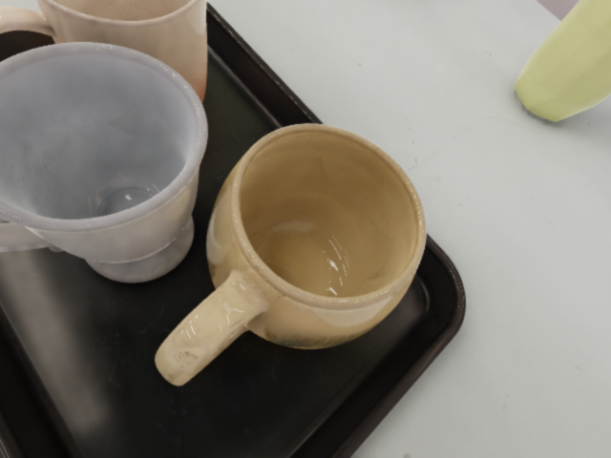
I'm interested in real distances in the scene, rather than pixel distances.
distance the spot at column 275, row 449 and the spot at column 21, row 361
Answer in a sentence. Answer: I'd say 0.136 m.
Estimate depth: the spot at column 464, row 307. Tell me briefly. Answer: Depth: 0.212 m.
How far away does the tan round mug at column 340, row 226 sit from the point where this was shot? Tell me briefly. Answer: Approximately 0.220 m.
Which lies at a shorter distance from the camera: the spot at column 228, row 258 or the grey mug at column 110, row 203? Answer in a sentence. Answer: That's the spot at column 228, row 258.
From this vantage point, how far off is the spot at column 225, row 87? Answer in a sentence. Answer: I'd estimate 0.272 m.
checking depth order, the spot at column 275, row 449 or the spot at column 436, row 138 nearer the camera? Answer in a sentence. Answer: I'd say the spot at column 275, row 449.
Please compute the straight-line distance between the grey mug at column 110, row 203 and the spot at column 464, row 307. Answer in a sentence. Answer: That's roughly 0.218 m.
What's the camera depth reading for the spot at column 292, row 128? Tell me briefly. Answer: Approximately 0.151 m.
